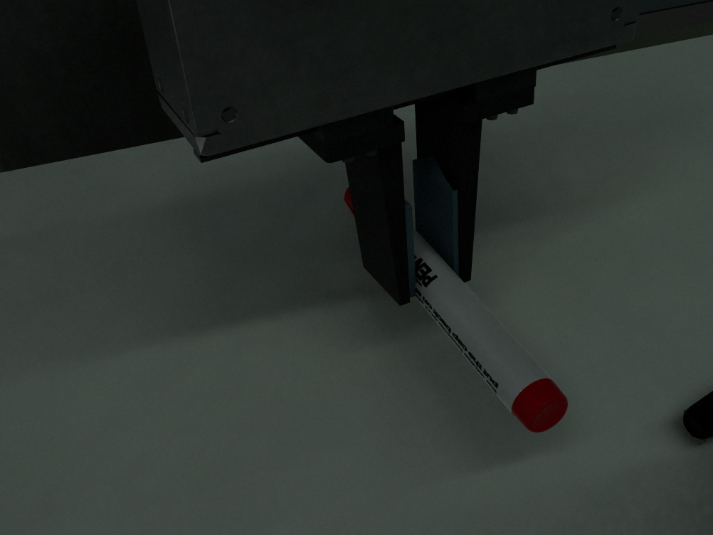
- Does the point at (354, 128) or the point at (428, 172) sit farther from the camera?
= point at (428, 172)
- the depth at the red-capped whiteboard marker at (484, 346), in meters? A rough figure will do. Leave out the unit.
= 0.26
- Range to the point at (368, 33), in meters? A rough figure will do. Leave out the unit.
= 0.23
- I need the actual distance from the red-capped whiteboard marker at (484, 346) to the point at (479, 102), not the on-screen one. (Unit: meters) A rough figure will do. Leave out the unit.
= 0.08
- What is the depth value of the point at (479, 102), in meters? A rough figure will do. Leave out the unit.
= 0.26
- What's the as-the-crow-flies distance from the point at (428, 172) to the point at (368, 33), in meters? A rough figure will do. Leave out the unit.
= 0.07
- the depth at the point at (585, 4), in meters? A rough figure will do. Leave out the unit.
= 0.26
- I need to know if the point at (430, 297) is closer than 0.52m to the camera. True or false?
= true
